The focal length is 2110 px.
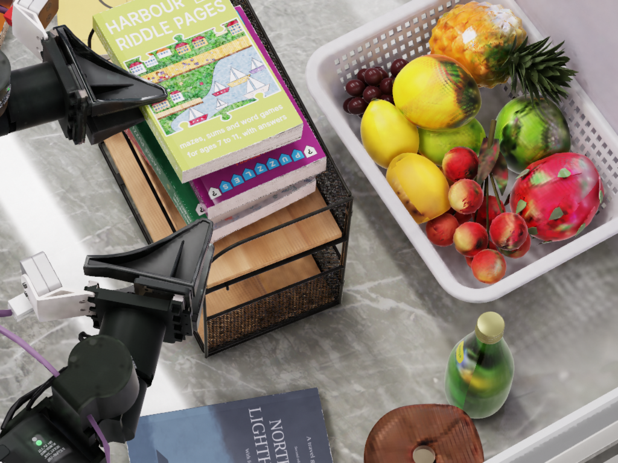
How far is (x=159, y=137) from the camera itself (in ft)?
6.622

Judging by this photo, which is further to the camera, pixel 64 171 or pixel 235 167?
pixel 64 171

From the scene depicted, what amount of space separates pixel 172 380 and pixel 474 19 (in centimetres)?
51.2

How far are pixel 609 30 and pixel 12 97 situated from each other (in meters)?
0.617

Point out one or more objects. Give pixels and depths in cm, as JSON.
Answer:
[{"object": "green glass bottle", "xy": [469, 377], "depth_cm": 214.8}, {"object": "red dragon fruit", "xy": [563, 182], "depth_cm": 226.5}, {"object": "orange pineapple", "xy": [462, 36], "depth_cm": 230.3}, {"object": "light green book", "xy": [234, 91], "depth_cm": 204.0}, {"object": "large yellow fruit", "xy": [438, 94], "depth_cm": 225.9}]

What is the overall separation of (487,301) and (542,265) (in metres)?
0.072

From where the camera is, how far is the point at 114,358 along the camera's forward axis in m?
1.782

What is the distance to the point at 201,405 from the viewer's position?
7.343 feet

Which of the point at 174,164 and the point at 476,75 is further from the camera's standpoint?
the point at 476,75

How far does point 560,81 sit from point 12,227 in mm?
622

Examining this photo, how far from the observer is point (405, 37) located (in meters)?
2.362

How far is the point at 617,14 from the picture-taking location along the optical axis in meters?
2.122

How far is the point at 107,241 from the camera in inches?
91.46

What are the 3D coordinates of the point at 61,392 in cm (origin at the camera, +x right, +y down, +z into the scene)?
(-20.8, 13.5, 177.2)

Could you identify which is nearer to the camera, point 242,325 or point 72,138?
point 72,138

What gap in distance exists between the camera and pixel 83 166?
7.758 feet

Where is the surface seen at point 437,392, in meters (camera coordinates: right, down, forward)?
(0.138, 0.172, 2.249)

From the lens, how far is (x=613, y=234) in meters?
2.222
